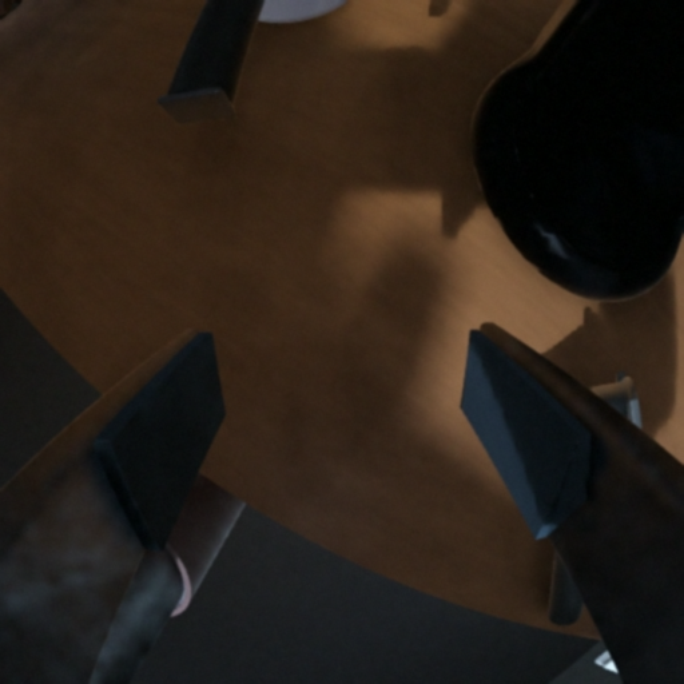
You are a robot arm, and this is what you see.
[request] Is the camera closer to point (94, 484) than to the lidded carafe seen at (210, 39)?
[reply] yep
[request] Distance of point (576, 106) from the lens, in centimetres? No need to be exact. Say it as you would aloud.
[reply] fifteen centimetres
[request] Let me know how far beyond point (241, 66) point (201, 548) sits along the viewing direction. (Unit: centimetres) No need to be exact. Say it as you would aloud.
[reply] twenty-two centimetres
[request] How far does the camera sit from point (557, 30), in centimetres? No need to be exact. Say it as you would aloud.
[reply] ten centimetres
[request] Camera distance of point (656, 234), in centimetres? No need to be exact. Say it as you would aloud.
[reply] fifteen centimetres
